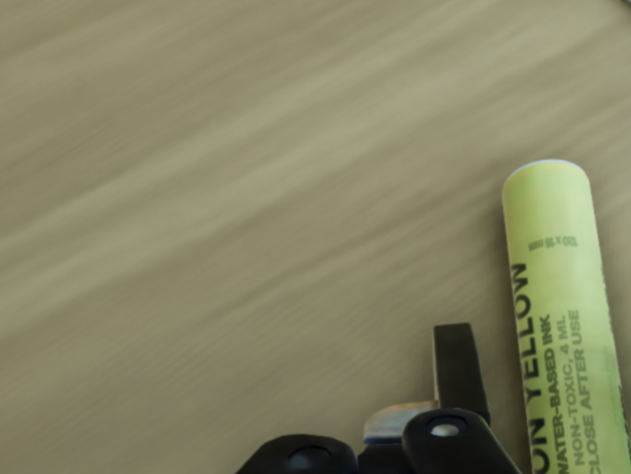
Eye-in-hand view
Operator: The spot at column 32, row 270 is on the left or the right of the end effector?
Robot: left
Operator: Vertical misalignment, gripper frame, to the yellow marker at column 540, row 215: how much and which way? Report lengths in inches.
Robot: 1.0 inches up
Operator: Checking alignment with the spot at column 452, row 292: does the arm go left or right?
Robot: left
